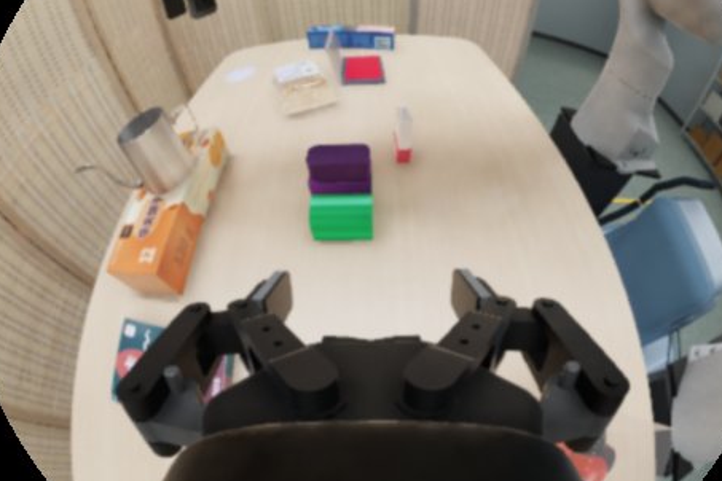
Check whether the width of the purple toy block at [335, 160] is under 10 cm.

yes

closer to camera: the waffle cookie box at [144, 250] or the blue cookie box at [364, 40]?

the waffle cookie box

